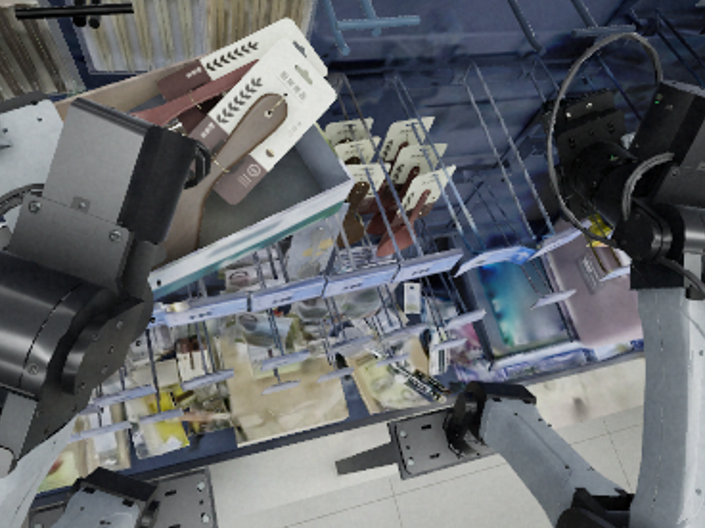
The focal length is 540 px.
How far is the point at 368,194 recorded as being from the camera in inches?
31.63

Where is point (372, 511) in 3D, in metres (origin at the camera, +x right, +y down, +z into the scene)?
(0.061, 0.742, 1.619)

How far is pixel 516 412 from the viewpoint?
0.617 m

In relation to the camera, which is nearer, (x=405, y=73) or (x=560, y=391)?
(x=405, y=73)

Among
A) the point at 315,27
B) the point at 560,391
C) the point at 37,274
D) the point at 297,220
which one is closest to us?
the point at 37,274

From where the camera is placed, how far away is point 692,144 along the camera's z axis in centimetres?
39.3

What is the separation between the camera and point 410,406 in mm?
1594

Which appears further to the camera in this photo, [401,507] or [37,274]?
[401,507]

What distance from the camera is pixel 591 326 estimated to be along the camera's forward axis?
1.409 meters

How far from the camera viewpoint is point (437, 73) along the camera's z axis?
827 millimetres

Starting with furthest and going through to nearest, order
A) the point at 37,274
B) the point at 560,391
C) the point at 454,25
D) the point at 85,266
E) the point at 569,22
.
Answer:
the point at 560,391, the point at 569,22, the point at 454,25, the point at 85,266, the point at 37,274

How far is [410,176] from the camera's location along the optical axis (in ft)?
2.660

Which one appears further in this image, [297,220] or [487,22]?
[487,22]

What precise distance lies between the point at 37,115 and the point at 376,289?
31.08 inches

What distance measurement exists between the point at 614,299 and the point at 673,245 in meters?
1.007

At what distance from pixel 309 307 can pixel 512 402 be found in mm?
495

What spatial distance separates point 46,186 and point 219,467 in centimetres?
149.9

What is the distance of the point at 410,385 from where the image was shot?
1616 millimetres

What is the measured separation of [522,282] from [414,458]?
2.994 feet

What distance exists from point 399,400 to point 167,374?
660 mm

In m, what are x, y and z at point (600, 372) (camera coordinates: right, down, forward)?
(0.899, 0.392, 1.954)

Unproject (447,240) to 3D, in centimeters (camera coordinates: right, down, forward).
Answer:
(28.0, -7.1, 159.2)

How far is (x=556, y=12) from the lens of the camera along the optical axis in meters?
0.821
